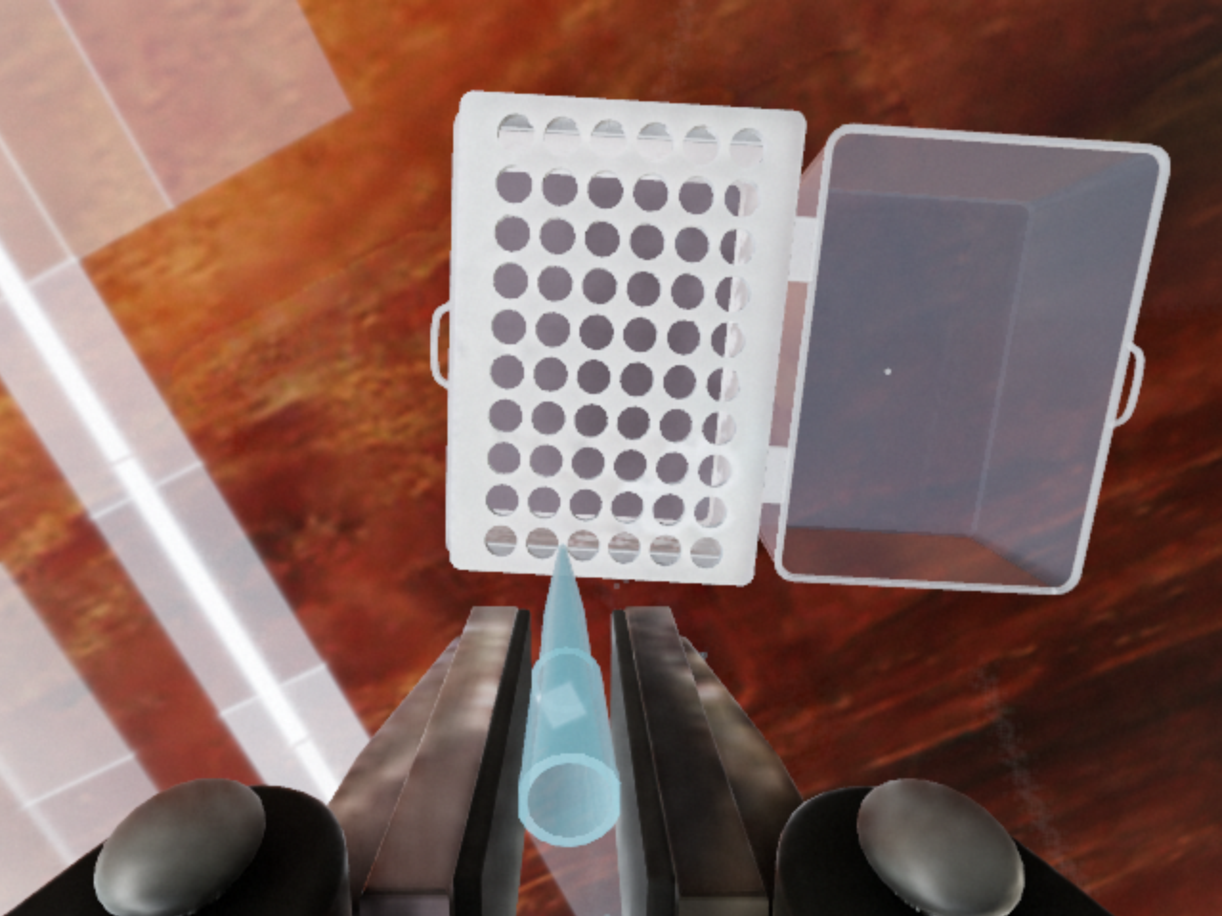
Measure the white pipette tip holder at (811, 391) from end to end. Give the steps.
Real span ≈ 19.0 cm
Endpoints: (432, 328), (1143, 371)
Span in the image = √((1143 - 432)² + (371 - 328)²) = 712 px
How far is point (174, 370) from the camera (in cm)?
19.9
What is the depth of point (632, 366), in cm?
19.6
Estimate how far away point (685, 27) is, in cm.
18.0
